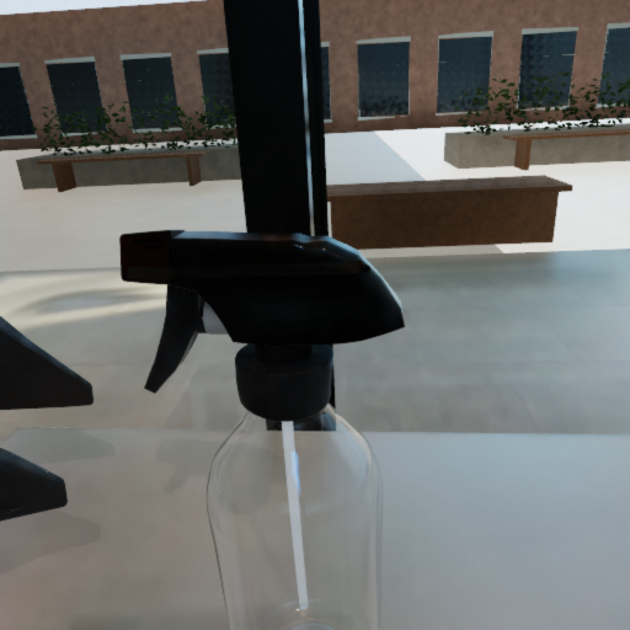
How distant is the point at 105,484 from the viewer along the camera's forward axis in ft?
1.13

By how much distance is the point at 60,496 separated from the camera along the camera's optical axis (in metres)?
0.21

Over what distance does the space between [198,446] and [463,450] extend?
187 mm

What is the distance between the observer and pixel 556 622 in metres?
0.24

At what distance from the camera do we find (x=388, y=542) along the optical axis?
0.29 meters

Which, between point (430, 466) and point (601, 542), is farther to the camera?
point (430, 466)

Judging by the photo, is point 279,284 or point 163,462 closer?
point 279,284

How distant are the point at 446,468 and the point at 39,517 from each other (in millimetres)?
256

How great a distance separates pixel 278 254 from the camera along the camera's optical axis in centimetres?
15.3

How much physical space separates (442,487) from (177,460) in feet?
0.59

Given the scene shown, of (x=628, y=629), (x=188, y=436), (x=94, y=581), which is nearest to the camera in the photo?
(x=628, y=629)

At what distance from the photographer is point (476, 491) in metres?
0.32

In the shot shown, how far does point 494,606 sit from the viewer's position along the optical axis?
0.25 m

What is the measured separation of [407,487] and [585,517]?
0.329ft

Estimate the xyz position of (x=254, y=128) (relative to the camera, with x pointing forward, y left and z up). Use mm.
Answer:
(349, 41, 125)

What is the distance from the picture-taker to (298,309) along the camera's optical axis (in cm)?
15.6

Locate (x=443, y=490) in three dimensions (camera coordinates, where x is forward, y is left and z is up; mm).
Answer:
(323, -80, -109)

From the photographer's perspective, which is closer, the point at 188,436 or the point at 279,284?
the point at 279,284

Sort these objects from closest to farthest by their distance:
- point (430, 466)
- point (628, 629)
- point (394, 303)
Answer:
1. point (394, 303)
2. point (628, 629)
3. point (430, 466)

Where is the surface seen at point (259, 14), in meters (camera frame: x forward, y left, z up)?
(0.324, 0.035, 0.187)

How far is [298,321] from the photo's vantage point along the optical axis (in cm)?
15.6

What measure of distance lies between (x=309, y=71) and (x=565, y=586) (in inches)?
13.81

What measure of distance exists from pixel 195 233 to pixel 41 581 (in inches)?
8.94
